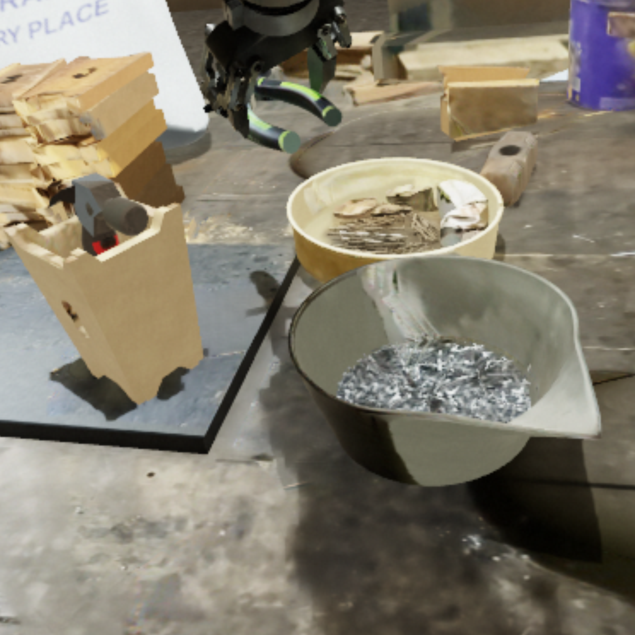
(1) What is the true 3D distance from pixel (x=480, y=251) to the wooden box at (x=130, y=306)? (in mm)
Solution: 378
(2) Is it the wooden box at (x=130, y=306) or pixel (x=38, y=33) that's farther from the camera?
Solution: pixel (x=38, y=33)
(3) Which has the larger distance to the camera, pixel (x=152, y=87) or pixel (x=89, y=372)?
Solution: pixel (x=152, y=87)
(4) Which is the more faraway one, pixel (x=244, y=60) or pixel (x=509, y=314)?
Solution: pixel (x=509, y=314)
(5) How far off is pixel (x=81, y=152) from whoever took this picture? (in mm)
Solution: 869
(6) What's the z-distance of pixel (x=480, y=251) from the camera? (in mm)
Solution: 789
